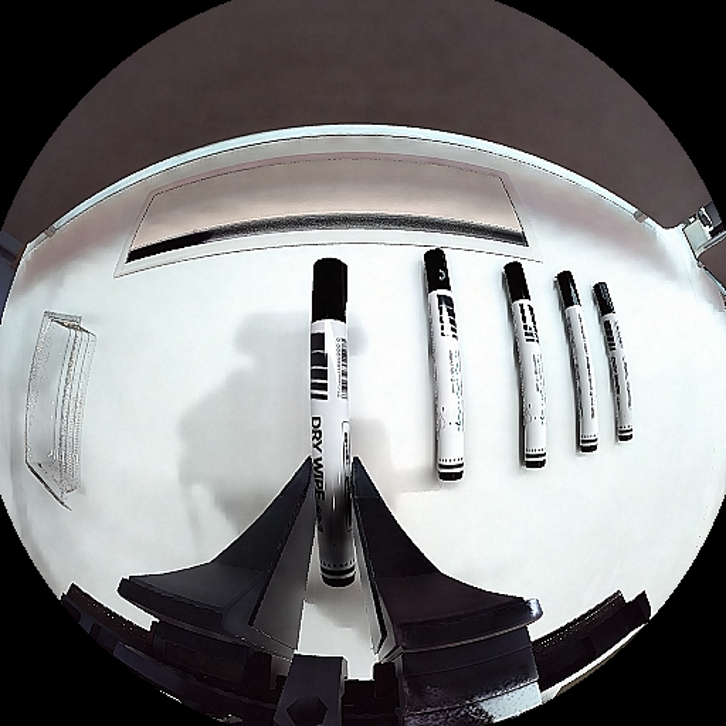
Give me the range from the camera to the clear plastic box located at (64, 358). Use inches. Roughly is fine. 6 in
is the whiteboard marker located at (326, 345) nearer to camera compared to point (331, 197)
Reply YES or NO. YES
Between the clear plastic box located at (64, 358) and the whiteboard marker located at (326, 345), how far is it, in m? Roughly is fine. 0.30 m
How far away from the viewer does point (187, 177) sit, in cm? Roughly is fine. 19 cm
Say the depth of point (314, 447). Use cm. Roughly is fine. 10 cm
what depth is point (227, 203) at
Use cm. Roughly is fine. 18 cm
